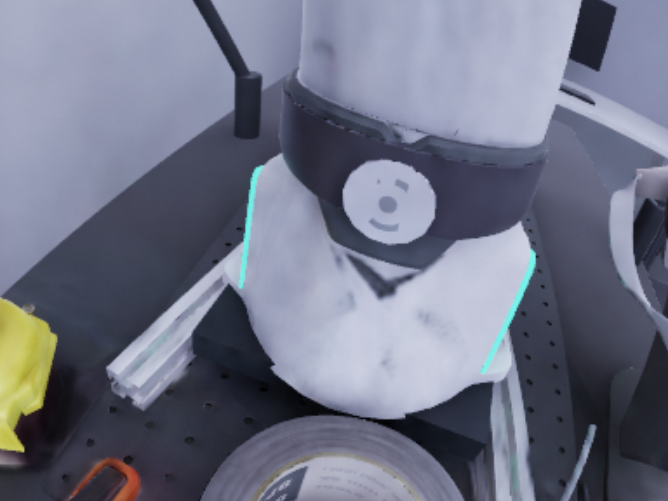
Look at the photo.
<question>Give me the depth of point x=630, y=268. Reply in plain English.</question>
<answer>Close to 23.6 cm.</answer>
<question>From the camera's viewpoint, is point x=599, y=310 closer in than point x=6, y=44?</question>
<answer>yes</answer>
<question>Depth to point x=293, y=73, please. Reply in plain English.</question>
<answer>19.8 cm or so.</answer>
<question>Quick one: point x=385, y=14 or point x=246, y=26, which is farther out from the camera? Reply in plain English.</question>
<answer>Looks like point x=246, y=26.</answer>
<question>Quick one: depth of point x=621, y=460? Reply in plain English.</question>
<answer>Estimated at 27.8 cm.</answer>
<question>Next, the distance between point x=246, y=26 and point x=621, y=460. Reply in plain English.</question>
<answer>165.6 cm or so.</answer>
